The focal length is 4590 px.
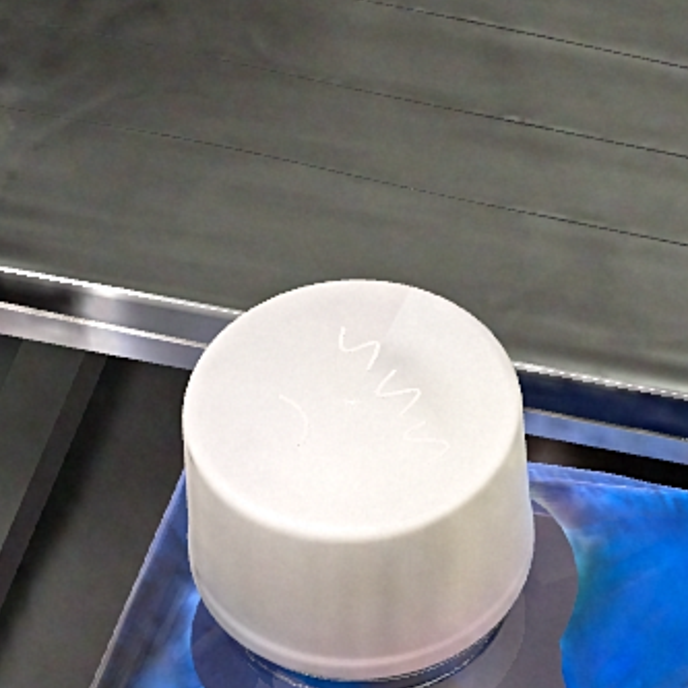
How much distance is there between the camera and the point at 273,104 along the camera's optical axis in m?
0.597

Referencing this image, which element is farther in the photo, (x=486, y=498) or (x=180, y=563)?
(x=180, y=563)

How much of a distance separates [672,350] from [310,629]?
72 mm

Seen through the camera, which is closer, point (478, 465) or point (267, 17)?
point (478, 465)

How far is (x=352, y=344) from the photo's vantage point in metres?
0.524

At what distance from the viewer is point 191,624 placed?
0.544 m

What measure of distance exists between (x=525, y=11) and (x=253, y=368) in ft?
0.333

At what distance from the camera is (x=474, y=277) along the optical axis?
0.576m

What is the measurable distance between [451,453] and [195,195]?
3.42 inches

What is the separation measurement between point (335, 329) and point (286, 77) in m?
0.082

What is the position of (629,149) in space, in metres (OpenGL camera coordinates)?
(0.037, 0.025, -0.588)

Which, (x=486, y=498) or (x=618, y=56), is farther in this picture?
(x=618, y=56)

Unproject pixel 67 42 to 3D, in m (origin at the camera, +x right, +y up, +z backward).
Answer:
(-0.037, 0.040, -0.606)

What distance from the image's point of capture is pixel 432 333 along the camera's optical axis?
524 mm

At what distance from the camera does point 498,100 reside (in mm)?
595

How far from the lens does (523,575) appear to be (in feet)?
1.739

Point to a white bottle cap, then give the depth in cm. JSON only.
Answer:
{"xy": [428, 529], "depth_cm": 50.8}

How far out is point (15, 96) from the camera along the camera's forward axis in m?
0.600
